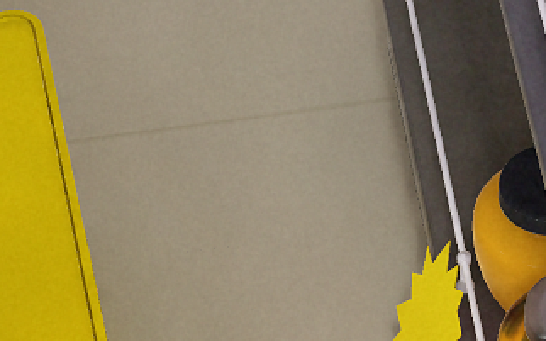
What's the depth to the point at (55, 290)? 1.94 metres
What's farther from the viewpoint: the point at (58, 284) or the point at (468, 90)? the point at (468, 90)
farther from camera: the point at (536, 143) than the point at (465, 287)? no
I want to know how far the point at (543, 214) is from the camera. 2.01 metres
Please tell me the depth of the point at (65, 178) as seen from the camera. 2.01 metres
